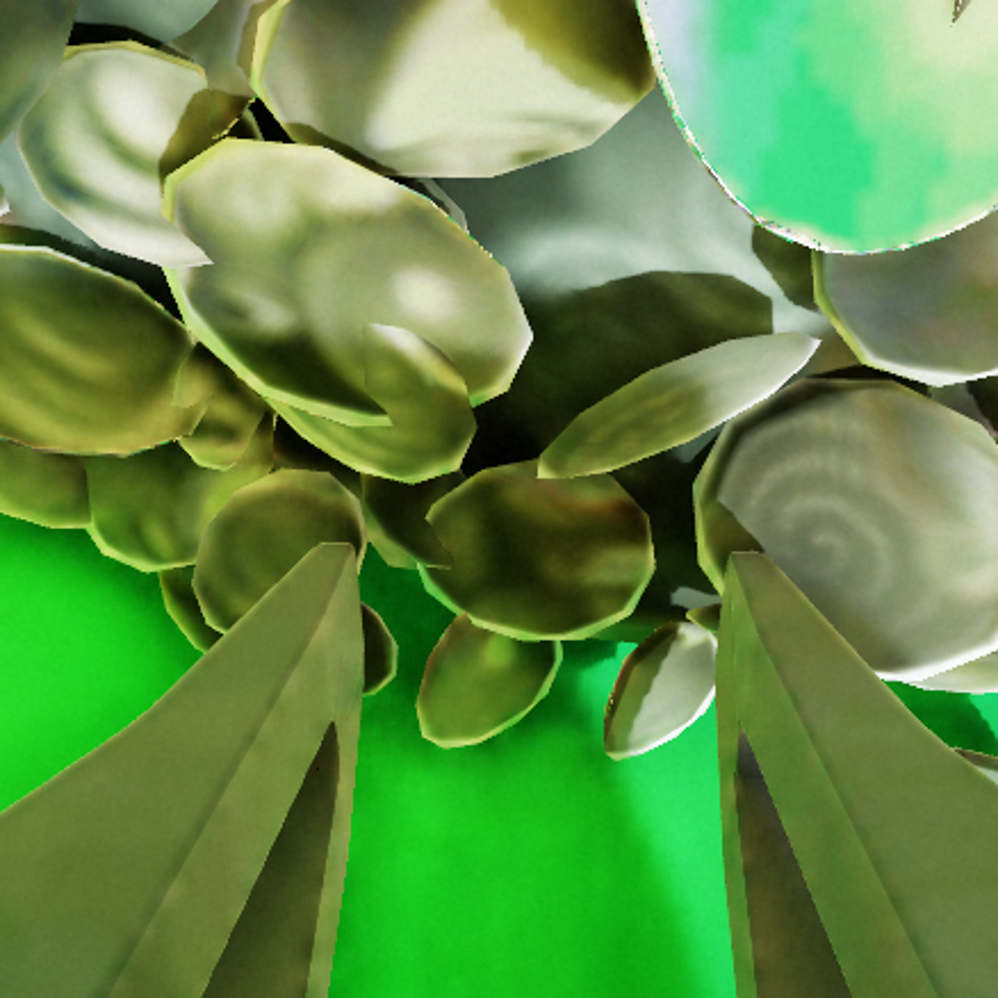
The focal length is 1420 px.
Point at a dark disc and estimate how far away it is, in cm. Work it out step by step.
Position in the image: (543, 534)
Edge pixels: (433, 530), (653, 574)
Size in the image = sqrt((653 - 433)^2 + (574 - 530)^2) = 224 px
Real size ≈ 2.0 cm
Distance = focal length * real size / size in the image = 1420 * 2.0 / 224 = 12.7 cm
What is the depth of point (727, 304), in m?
0.109
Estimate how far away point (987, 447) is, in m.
0.107
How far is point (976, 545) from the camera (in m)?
0.109
